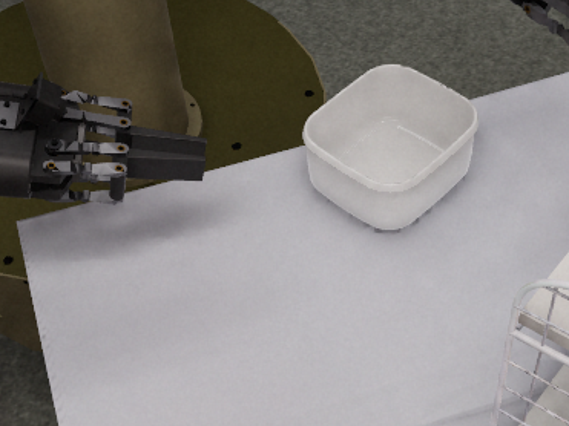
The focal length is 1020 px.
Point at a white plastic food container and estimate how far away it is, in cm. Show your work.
Position in the image: (382, 127)
Endpoints: (328, 198), (452, 88)
Size in pixels = √((452 − 328)² + (198 − 88)²) = 166 px
Real size ≈ 13.7 cm
Distance = focal length × real size ÷ size in pixels = 1020 × 13.7 ÷ 166 = 84.2 cm
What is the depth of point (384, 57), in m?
1.920
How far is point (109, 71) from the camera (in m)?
1.142
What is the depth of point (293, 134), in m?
1.297
